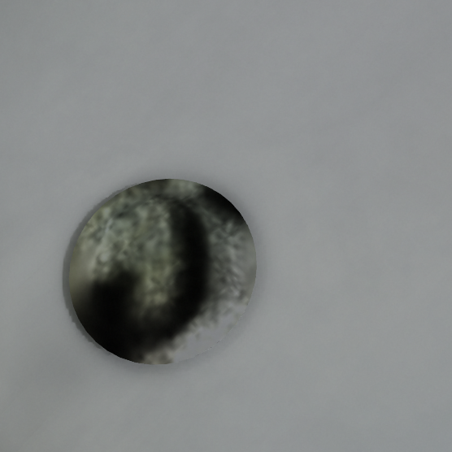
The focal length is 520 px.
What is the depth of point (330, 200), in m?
0.154
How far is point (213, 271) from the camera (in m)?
0.146
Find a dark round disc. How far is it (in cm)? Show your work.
Position in the image: (169, 249)
Edge pixels: (94, 340), (231, 202)
Size in pixels = sqrt((231 - 94)**2 + (340 - 202)**2) = 194 px
True size ~ 5.6 cm
Depth = focal length * true size / size in pixels = 520 * 5.6 / 194 = 15.0 cm
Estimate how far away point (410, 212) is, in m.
0.149
